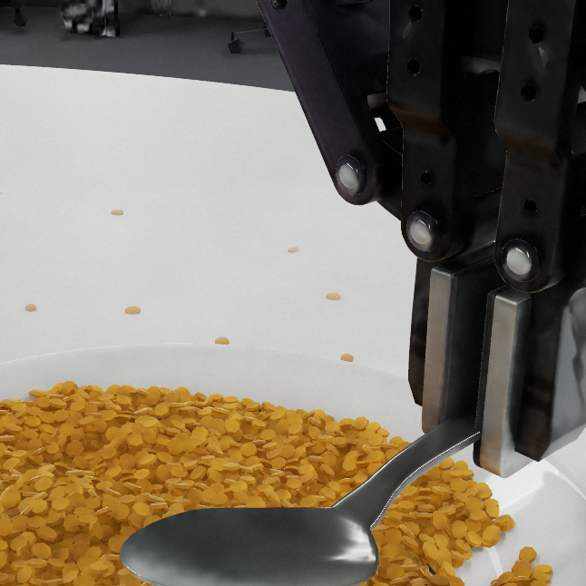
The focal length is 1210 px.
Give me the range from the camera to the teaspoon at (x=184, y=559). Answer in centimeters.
~18.5 cm.
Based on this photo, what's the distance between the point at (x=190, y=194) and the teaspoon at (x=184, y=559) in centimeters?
~34.4 cm.
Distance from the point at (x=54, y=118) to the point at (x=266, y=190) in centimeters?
~16.1 cm.
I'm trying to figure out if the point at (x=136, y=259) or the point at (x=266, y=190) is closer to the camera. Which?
The point at (x=136, y=259).
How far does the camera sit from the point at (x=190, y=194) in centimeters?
~51.8 cm.
